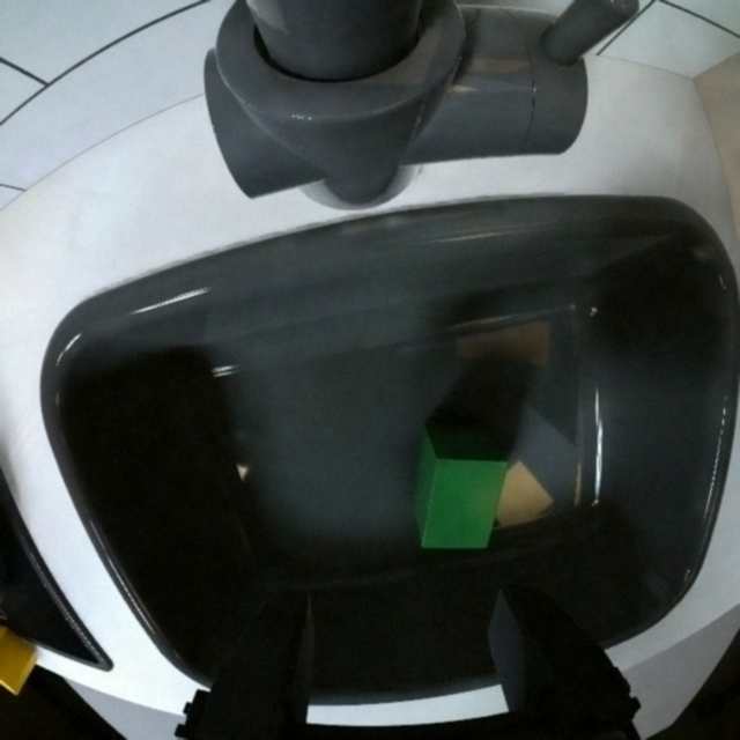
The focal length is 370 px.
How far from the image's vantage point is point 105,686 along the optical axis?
0.438 ft

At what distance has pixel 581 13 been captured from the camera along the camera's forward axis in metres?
0.027

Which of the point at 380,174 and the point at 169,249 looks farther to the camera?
the point at 169,249

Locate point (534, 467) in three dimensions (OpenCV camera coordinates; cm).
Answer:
(7.8, 4.6, 16.2)

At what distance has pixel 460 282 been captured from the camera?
118mm

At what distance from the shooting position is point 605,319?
141 millimetres

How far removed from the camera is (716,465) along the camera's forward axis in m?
0.093

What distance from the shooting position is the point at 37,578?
4.34 inches

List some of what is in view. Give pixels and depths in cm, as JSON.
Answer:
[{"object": "green block", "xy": [467, 505], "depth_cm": 12.5}]

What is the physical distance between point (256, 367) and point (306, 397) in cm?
2.5

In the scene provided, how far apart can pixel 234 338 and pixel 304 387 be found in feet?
0.119

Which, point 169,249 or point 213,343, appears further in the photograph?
point 213,343

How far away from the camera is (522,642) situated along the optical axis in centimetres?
6.6

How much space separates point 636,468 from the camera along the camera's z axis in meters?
0.137

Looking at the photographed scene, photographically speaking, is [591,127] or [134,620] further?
[134,620]

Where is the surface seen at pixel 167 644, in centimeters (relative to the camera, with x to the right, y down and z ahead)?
(-8.5, 11.6, 11.1)

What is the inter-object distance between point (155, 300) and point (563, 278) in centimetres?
14.2

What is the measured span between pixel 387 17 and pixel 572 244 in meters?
0.081
